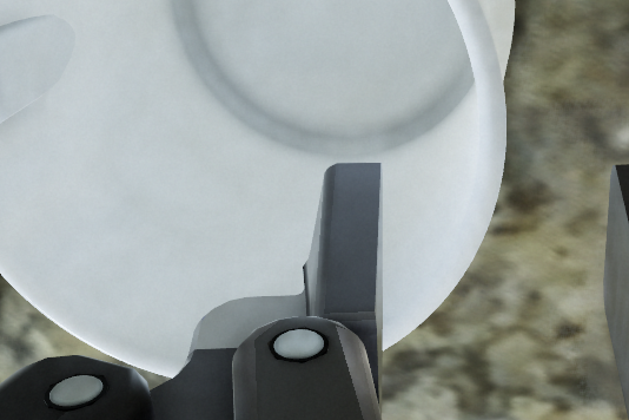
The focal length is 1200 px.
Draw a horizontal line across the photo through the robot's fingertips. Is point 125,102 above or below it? Above
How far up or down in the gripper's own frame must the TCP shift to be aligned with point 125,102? Down by 1.9 centimetres
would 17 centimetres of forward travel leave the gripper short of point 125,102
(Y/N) N
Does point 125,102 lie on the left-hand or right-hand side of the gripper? Left
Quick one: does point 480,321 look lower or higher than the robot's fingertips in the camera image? Lower
